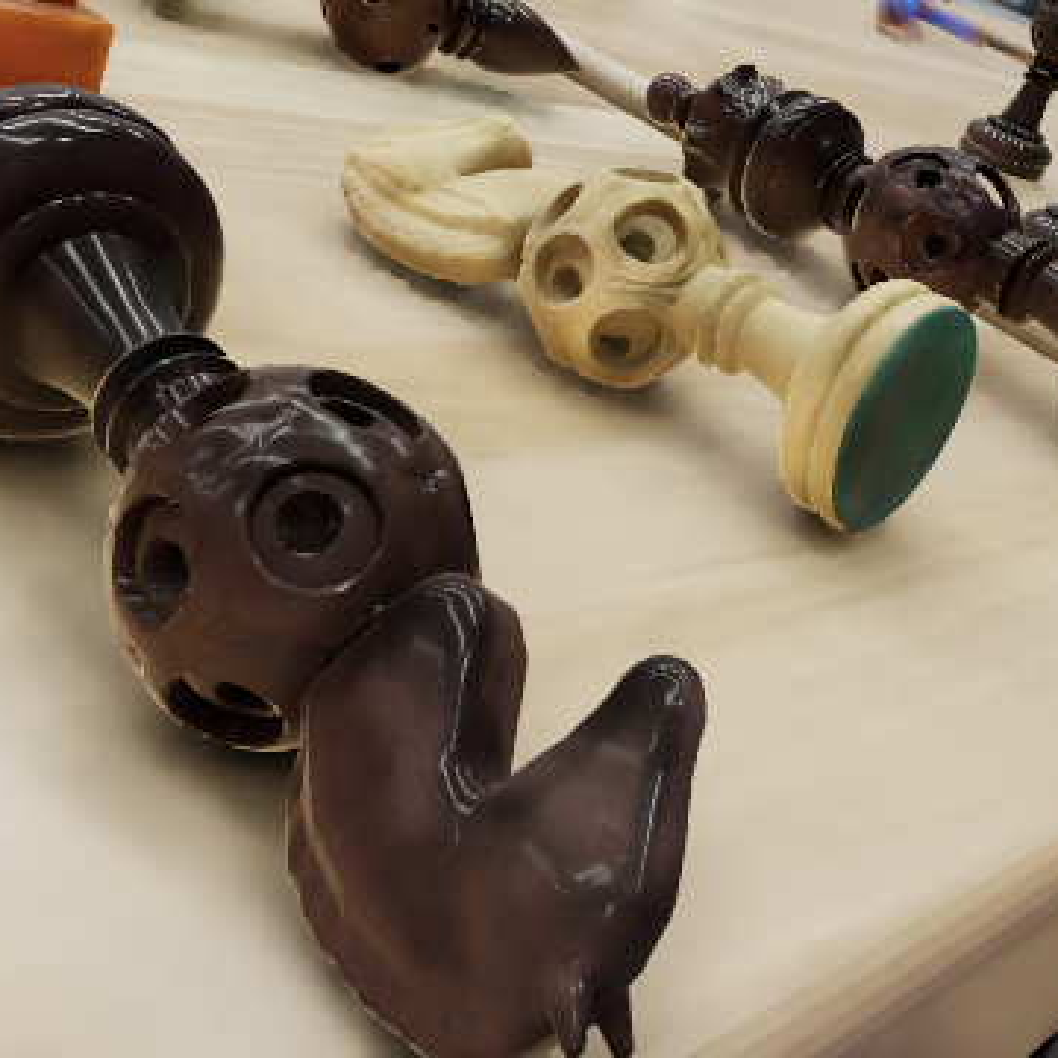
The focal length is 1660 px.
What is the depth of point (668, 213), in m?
0.206
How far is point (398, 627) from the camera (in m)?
0.107
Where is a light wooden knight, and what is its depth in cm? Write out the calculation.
Pixel: (580, 260)
Edge pixels: (598, 381), (705, 200)
Size in pixels = √((705 - 598)² + (381 - 200)²) = 210 px
Real size ≈ 2.6 cm
Depth = focal length × real size / size in pixels = 1660 × 2.6 / 210 = 20.6 cm
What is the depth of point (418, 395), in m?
0.189
